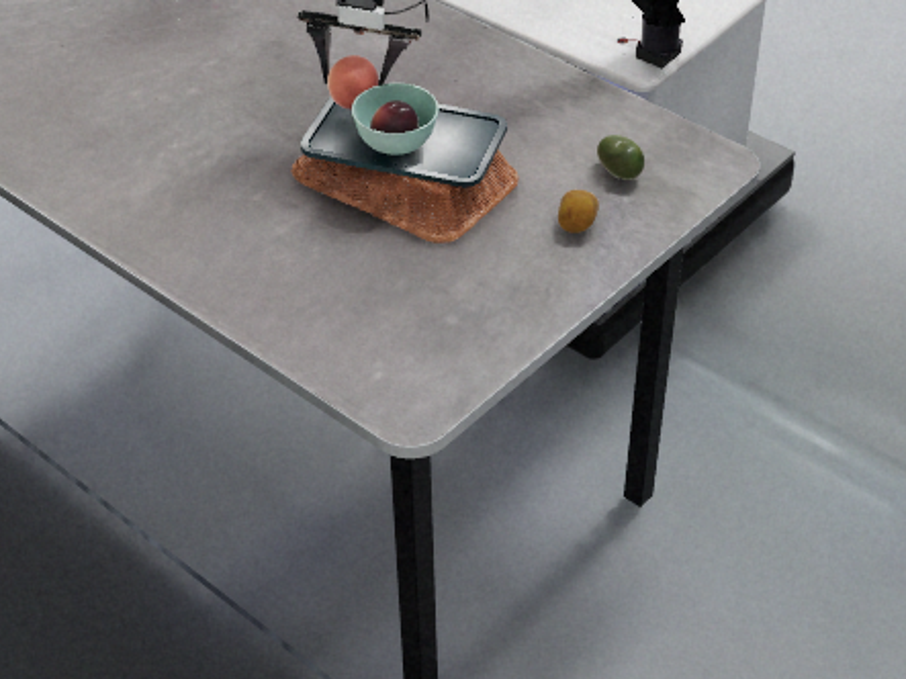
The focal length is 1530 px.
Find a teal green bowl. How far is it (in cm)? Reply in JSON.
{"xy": [430, 103], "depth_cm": 215.6}
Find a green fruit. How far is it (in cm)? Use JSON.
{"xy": [626, 154], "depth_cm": 218.3}
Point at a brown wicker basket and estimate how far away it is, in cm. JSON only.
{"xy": [344, 187], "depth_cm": 218.2}
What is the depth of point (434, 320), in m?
2.01
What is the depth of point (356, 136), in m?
2.18
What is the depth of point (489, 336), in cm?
199.2
